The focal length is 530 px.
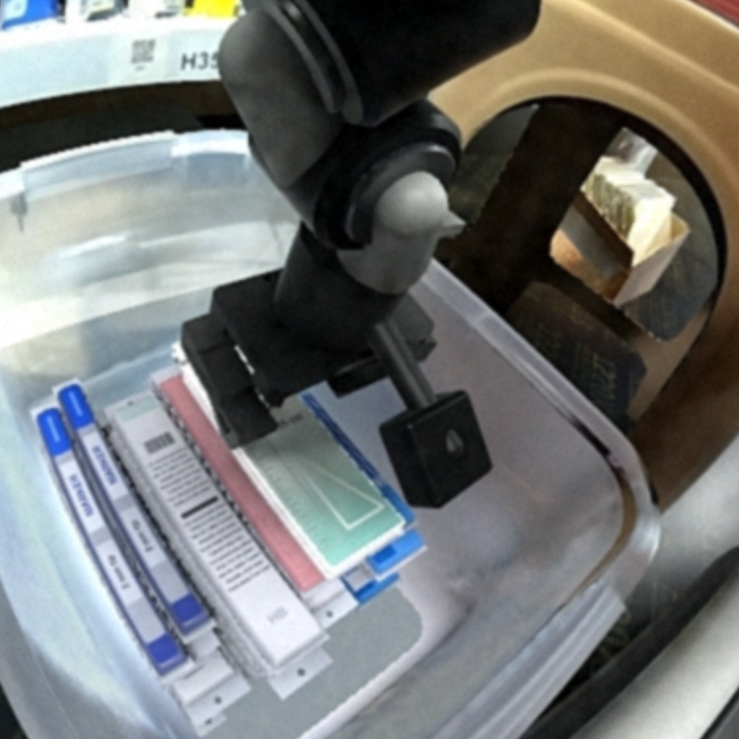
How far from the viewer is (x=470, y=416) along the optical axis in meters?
0.236

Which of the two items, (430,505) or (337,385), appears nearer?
(430,505)

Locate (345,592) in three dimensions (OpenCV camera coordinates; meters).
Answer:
(-0.021, 0.167, 0.379)

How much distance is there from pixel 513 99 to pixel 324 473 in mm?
263

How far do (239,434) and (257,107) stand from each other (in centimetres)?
15.2

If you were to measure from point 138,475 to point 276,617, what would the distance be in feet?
0.481

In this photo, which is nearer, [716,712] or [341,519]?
[716,712]

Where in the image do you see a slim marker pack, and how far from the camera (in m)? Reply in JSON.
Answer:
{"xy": [81, 497], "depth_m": 0.312}

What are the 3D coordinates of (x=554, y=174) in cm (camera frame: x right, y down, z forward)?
(20.7, -23.4, 57.2)

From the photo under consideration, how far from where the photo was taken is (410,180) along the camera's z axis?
0.503ft

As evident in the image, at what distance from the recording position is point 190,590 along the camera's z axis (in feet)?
0.955

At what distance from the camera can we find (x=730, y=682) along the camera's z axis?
211 millimetres

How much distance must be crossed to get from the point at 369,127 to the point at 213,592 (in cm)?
28.5

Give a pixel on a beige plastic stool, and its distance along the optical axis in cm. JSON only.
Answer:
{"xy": [734, 133], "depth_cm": 20.1}

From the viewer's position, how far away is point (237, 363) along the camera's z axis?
25.2cm

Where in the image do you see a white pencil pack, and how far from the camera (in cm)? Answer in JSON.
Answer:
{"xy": [314, 667], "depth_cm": 30.1}

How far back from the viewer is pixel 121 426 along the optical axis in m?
0.360

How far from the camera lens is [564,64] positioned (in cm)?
24.7

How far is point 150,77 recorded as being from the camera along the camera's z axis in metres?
0.393

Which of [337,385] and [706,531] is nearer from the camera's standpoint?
[337,385]
